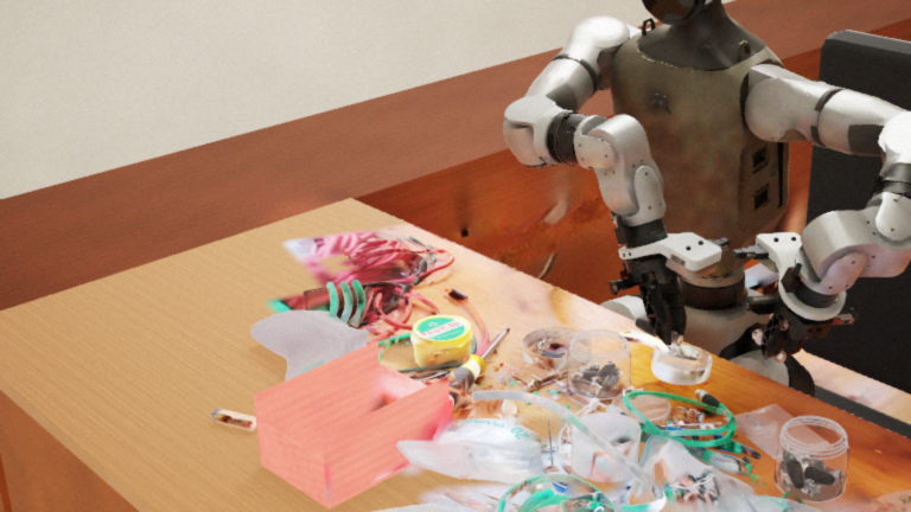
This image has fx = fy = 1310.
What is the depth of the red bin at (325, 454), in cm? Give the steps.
Actual span ~ 21.3 cm
Edge pixels: (262, 464), (448, 383)
Span in the image = sqrt((448 - 262)**2 + (464 - 383)**2) = 203 px
Depth = focal length * actual span / span in the image = 1310 * 21.3 / 203 = 137.5 cm
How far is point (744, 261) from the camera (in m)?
1.666
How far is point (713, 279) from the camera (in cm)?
168.3
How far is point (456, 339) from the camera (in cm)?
154.2
